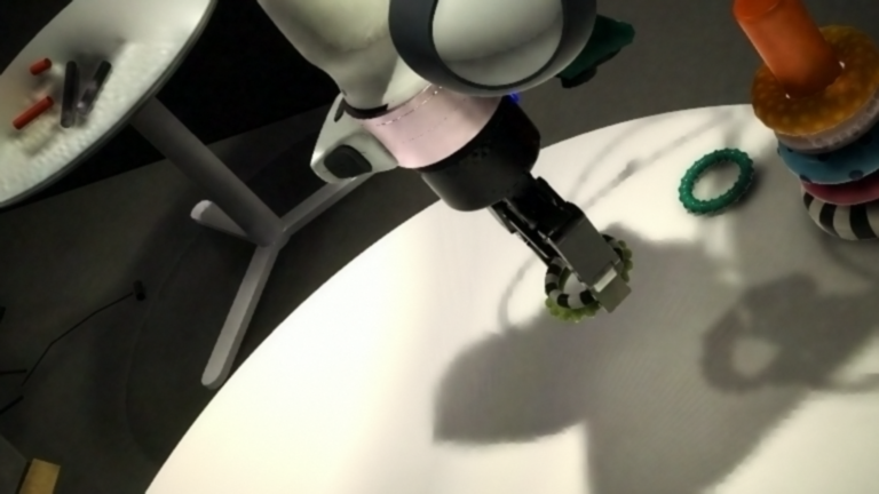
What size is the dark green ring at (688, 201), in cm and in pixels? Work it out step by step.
Actual size ≈ 6.0 cm
Edges: (683, 203), (749, 158)
Size in pixels = √((749 − 683)² + (203 − 158)²) = 80 px
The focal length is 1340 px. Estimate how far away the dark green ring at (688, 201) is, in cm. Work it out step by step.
Depth = focal length × actual size / size in pixels = 1340 × 6.0 / 80 = 100.5 cm
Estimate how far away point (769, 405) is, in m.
0.881
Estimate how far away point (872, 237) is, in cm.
91.6
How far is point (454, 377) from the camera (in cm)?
108.8
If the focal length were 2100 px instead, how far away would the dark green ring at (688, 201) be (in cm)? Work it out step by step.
Depth = focal length × actual size / size in pixels = 2100 × 6.0 / 80 = 157.5 cm
